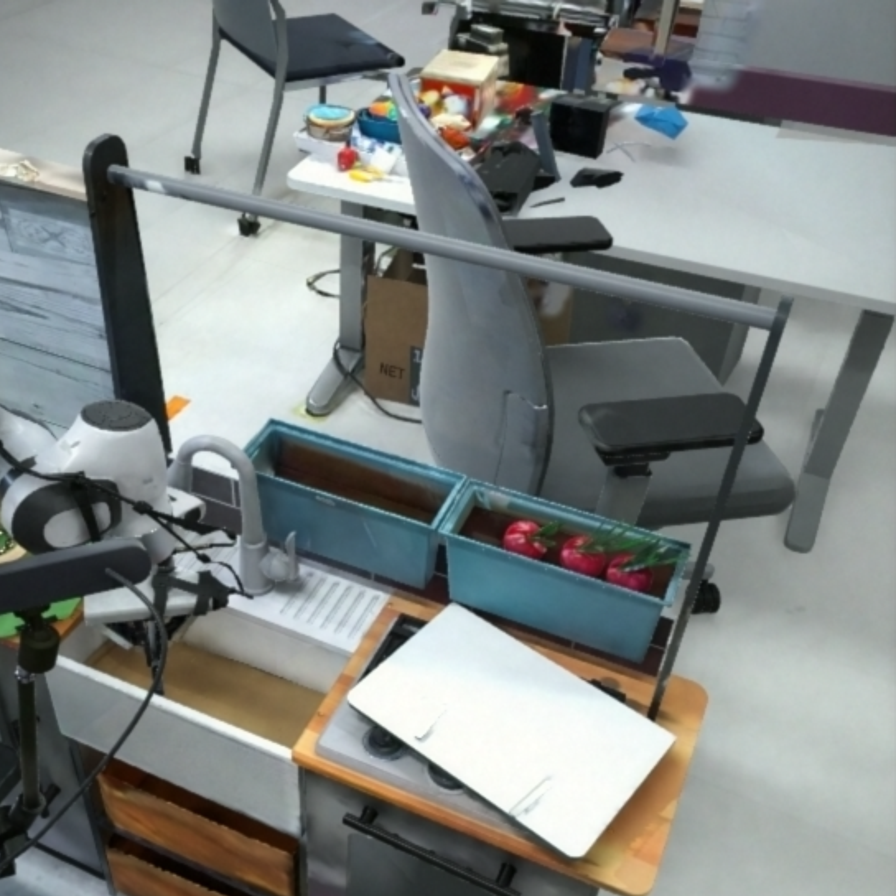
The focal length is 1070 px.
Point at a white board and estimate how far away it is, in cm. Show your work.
Location: (527, 723)
Endpoints: (403, 645), (627, 802)
Apparent size = sqrt((627 - 403)^2 + (802 - 645)^2) = 274 px
True size ≈ 29.6 cm
Distance = focal length * true size / apparent size = 1070 * 29.6 / 274 = 115.6 cm
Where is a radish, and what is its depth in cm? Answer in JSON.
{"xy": [529, 544], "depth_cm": 117.0}
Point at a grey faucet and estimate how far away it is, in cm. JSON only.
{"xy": [236, 455], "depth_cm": 121.0}
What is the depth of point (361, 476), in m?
1.309
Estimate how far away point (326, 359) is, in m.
2.797
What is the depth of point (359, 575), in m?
1.356
